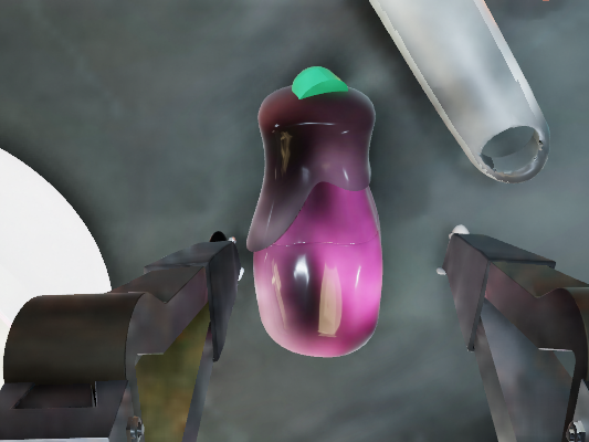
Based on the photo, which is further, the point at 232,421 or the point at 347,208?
the point at 232,421

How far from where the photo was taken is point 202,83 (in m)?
0.191

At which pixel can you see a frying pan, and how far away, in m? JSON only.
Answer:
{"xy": [461, 80], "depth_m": 0.144}

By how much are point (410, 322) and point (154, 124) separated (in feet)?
0.315

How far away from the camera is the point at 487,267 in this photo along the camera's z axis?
15.8 cm

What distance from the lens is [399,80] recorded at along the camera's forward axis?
7.34 inches

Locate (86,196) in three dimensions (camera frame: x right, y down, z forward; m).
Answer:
(-0.059, -0.007, 0.210)

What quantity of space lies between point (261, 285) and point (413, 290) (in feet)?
0.180

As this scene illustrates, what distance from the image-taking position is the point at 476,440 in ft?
0.812

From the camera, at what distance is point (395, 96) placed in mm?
189

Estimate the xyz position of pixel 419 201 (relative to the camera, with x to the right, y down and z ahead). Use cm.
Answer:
(3.5, -0.5, 20.3)

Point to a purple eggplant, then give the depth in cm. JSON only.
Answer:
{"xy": [316, 158], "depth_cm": 17.2}

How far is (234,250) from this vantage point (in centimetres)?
18.6

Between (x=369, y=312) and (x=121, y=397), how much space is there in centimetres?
8.8

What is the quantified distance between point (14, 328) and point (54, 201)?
8.6 cm

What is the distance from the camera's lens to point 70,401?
4.37 inches

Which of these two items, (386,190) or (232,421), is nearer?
(386,190)

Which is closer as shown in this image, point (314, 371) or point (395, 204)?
point (395, 204)

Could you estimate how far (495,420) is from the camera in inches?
6.13
